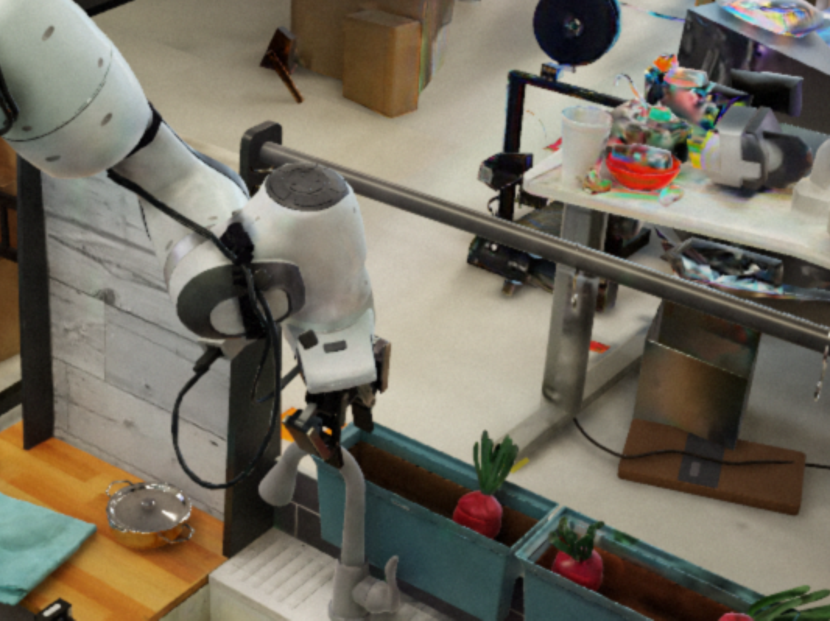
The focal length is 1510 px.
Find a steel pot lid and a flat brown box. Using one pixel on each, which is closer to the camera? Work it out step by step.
Steel pot lid: at (165, 508), depth ≈ 177.1 cm
Flat brown box: at (692, 472), depth ≈ 288.0 cm
Comparison: 177.1 < 288.0
Closer: steel pot lid
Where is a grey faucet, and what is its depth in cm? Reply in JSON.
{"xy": [352, 517], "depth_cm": 159.5}
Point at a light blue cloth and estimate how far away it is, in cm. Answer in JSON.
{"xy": [39, 543], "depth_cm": 174.4}
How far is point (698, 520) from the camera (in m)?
2.789
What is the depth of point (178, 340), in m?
1.741
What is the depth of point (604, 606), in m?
1.470
